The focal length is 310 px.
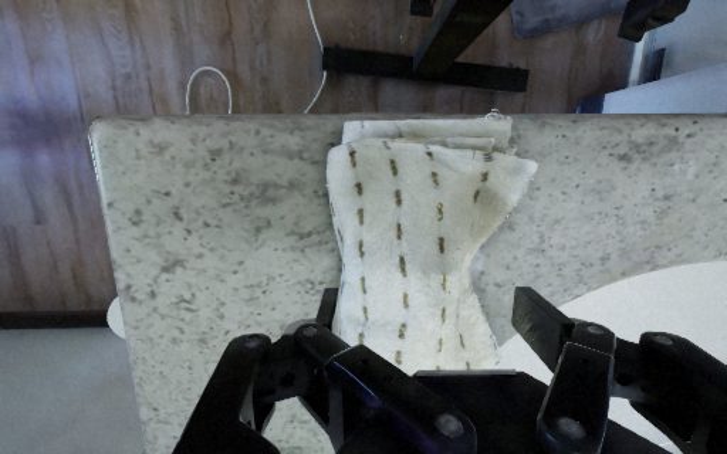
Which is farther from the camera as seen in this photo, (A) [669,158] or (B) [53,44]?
(B) [53,44]

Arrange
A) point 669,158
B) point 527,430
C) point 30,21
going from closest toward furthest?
point 527,430 < point 669,158 < point 30,21

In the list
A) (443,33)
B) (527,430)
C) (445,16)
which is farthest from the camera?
(443,33)

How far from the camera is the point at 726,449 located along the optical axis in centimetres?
8.4

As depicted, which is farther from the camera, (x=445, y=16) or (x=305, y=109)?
(x=305, y=109)

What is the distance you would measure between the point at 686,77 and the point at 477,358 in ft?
3.00

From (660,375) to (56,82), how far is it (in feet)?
4.74

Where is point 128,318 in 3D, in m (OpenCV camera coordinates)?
(-0.164, 0.064, 0.216)

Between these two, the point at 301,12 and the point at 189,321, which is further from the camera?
the point at 301,12

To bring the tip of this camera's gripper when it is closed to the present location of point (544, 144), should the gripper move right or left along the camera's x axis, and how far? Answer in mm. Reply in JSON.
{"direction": "right", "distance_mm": 83}

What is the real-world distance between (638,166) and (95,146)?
34.3 centimetres

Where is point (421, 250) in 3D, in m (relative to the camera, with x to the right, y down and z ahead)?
(0.031, 0.013, 0.166)

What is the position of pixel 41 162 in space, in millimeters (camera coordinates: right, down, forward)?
(-1051, -211, 1011)

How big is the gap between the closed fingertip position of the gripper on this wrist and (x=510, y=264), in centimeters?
8.3

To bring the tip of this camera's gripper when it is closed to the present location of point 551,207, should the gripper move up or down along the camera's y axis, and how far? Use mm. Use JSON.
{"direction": "up", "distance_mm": 49}

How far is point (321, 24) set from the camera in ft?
3.09

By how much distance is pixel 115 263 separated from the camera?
20.7 cm

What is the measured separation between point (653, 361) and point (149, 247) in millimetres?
260

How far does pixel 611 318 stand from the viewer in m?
0.36

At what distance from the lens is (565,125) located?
0.19 metres

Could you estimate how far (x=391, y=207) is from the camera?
17.1 cm

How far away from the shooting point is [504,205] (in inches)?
6.74

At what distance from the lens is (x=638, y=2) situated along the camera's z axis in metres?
0.28

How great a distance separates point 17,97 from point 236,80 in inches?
26.98

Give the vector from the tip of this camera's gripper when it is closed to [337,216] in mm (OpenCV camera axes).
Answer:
(-48, -43, 24)

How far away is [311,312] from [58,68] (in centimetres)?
128.6

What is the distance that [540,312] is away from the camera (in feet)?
0.42
